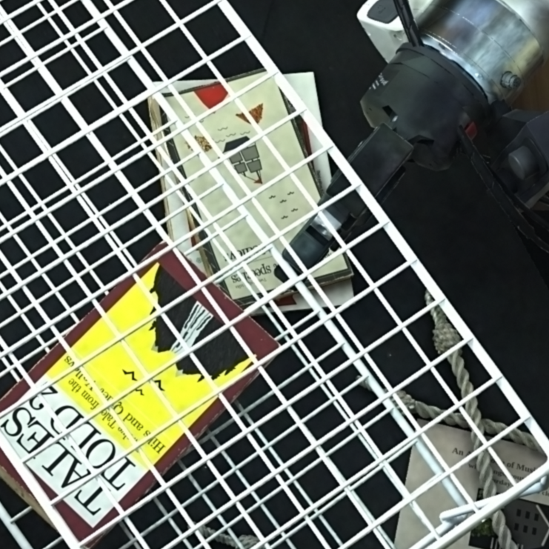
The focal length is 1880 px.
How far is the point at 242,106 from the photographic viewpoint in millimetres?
1069

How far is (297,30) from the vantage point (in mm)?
1511

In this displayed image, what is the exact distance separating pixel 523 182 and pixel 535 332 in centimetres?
23.0

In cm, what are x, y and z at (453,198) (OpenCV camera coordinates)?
(14.2, -6.1, 149.7)

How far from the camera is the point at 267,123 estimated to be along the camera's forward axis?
1.456m

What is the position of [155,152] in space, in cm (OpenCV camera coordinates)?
(-9.2, -9.4, 145.9)

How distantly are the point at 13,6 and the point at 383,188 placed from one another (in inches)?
15.52

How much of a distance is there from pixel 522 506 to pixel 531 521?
0.013m

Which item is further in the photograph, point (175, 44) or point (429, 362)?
point (175, 44)

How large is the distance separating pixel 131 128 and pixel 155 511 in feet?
0.977

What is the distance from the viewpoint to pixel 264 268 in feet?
4.657

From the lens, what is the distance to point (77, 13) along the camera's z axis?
1479mm

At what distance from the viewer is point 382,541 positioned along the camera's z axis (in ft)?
3.338

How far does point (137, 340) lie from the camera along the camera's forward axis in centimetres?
120.2

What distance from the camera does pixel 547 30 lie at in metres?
1.260

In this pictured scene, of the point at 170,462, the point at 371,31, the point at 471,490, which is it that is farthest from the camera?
the point at 471,490

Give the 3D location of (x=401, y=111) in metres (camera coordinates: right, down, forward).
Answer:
(0.083, -0.107, 1.234)

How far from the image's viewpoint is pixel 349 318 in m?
1.452

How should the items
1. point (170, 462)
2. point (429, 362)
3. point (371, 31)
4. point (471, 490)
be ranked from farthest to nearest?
point (471, 490) → point (371, 31) → point (170, 462) → point (429, 362)

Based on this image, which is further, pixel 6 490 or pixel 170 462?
pixel 6 490

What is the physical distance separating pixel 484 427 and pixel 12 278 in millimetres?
376

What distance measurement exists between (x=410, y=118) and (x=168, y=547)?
0.372m

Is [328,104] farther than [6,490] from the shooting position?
Yes
